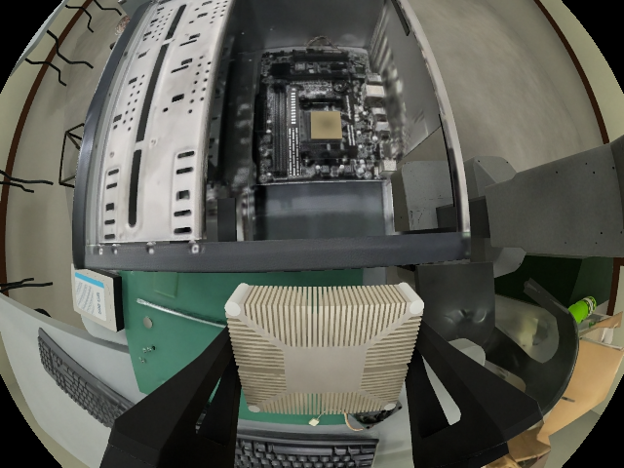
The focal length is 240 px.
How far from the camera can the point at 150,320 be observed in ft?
1.008

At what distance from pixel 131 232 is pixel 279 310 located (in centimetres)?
14.2

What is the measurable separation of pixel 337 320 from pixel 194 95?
0.183m

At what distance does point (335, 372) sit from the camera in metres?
0.089

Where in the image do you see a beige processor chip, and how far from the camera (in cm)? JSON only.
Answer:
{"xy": [322, 127], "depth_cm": 28.1}

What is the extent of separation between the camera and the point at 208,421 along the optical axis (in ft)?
0.242

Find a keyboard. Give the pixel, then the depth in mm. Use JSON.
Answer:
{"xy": [99, 396], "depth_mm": 281}

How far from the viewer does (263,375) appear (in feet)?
0.295

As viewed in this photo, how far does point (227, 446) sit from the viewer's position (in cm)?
6.6

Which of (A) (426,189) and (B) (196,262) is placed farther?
(A) (426,189)

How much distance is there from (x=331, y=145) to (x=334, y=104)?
0.211 feet

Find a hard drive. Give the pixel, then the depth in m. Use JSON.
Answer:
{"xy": [96, 299], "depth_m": 0.284}

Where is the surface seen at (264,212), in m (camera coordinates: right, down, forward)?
(-0.064, -0.030, 0.312)

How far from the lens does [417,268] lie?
602 millimetres

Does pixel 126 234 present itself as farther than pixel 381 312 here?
Yes

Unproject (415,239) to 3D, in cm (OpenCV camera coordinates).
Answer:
(6.5, 0.3, 13.8)

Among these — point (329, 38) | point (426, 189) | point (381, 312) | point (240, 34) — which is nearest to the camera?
point (381, 312)

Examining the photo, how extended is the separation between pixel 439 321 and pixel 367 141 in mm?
580

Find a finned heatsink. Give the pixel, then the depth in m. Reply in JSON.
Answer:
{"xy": [279, 376], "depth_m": 0.090}

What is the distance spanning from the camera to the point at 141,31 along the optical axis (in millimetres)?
142

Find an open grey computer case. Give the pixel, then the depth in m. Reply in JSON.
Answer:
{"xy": [153, 179], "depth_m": 0.143}

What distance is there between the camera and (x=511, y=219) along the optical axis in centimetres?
42.0
